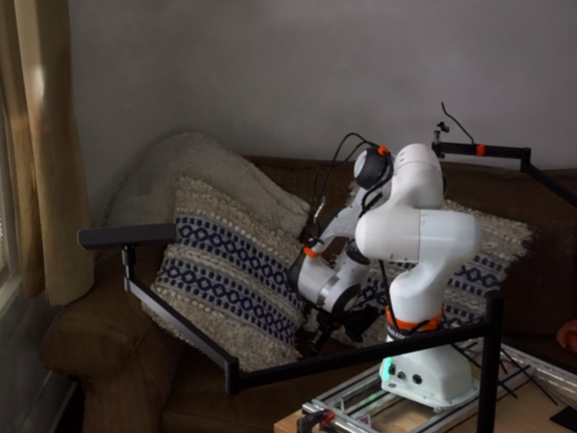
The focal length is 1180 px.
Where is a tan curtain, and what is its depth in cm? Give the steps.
Pixel: (46, 115)
Opposite edges: (10, 154), (80, 146)
Size in pixels = √((80 − 10)² + (154 − 146)²) = 70 px
True size ≈ 17.8 cm
Depth = focal length × true size ÷ size in pixels = 1180 × 17.8 ÷ 70 = 300.1 cm
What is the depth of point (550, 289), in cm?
328.6
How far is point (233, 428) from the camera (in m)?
2.970
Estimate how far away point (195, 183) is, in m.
3.241
